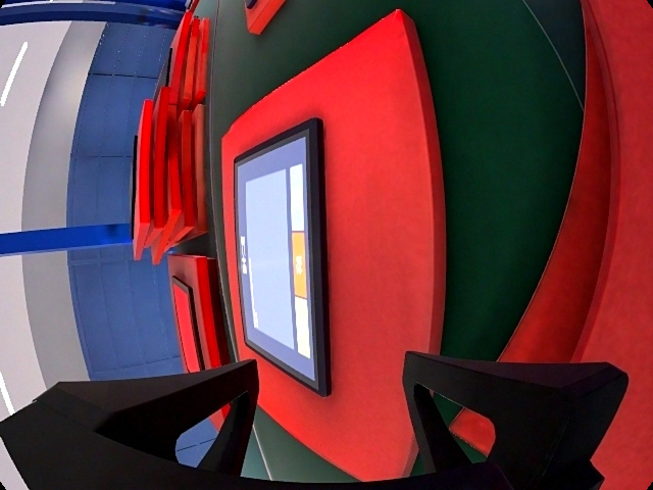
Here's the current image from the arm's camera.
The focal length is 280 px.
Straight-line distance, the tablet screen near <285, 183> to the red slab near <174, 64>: 21 in.
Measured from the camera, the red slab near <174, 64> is 19 in away.
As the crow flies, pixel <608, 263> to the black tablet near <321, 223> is 7 in.
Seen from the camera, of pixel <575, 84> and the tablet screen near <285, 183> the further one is the tablet screen near <285, 183>.
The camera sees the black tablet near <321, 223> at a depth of 9 in.
